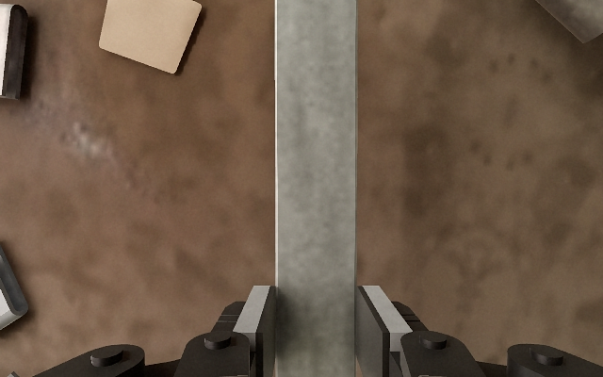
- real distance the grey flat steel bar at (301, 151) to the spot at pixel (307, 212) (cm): 1.8
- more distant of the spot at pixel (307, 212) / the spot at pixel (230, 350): spot at pixel (307, 212)
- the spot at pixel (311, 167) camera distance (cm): 11.0
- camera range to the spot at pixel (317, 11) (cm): 10.9
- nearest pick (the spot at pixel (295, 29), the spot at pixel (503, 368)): spot at pixel (503, 368)
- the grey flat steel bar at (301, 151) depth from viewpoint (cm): 11.0
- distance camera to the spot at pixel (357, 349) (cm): 11.1
